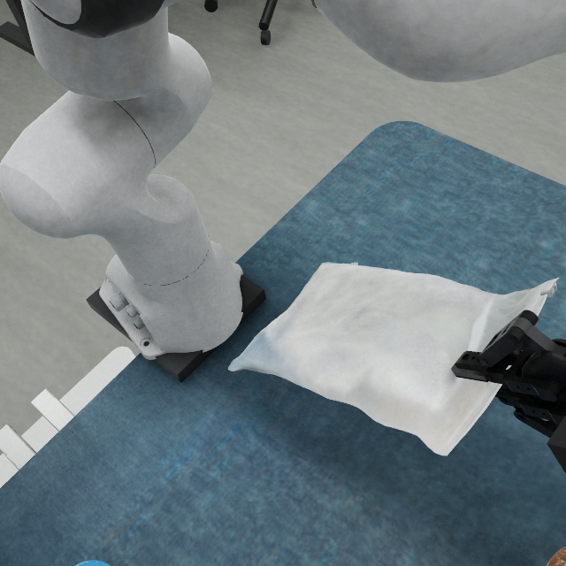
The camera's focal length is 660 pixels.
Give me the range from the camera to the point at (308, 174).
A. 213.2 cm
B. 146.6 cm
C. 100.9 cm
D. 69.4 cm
A.
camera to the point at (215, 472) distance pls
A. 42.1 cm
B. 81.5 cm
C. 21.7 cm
B.
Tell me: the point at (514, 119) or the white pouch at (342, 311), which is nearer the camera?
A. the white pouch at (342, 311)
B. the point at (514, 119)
A.
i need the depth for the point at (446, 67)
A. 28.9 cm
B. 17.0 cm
A.
